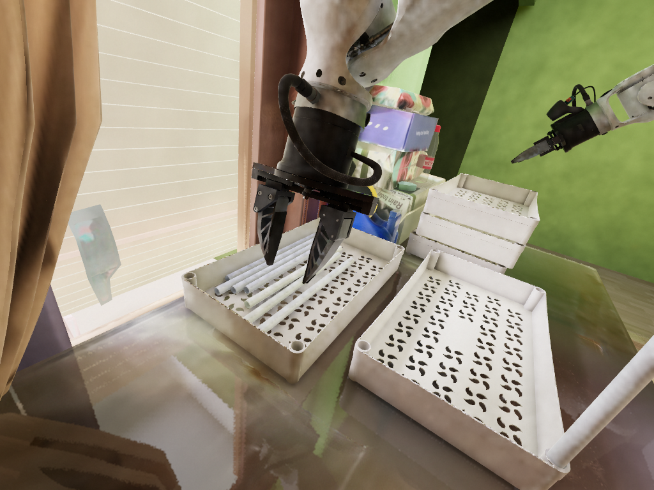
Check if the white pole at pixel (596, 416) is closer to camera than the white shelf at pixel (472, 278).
yes
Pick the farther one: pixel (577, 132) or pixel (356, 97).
Pixel (577, 132) is further.
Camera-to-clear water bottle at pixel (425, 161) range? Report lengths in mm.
That's 747 millimetres.
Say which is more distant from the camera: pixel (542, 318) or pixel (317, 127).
Pixel (542, 318), by depth.
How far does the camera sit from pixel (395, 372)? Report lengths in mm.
Its depth is about 291 millimetres.
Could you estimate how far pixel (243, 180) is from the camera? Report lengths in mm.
Around 593 millimetres.
